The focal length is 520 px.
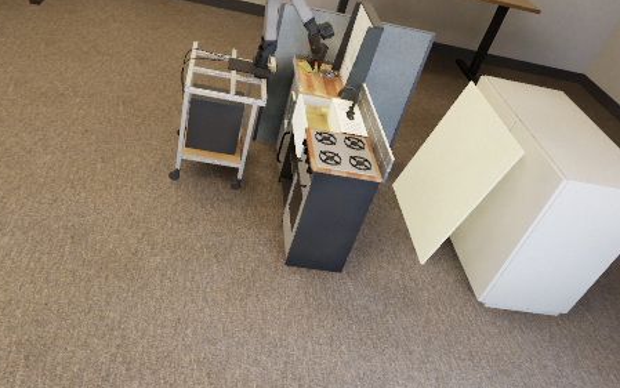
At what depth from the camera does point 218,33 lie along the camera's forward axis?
167.42 inches

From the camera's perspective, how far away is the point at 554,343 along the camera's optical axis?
7.743 feet

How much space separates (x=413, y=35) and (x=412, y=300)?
4.625 ft

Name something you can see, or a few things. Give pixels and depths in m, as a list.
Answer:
- oven [294,200]: 2.315 m

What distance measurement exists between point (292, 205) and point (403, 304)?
65.9cm

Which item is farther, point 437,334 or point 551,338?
point 551,338

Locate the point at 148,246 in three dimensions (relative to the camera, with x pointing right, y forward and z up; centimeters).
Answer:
(-68.4, 216.4, -22.1)

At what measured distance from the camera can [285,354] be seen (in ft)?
6.265

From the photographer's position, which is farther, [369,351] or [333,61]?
[333,61]

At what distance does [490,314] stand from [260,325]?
42.91 inches

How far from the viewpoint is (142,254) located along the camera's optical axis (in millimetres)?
2118

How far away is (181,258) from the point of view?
2.158m

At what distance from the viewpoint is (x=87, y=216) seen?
221.2 centimetres

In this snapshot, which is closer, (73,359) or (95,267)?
(73,359)

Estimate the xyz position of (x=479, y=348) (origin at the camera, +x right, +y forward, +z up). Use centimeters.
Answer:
(70.9, 220.8, -64.8)

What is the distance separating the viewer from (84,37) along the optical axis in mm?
3589

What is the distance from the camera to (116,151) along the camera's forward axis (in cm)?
264.5

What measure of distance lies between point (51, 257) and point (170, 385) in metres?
0.739
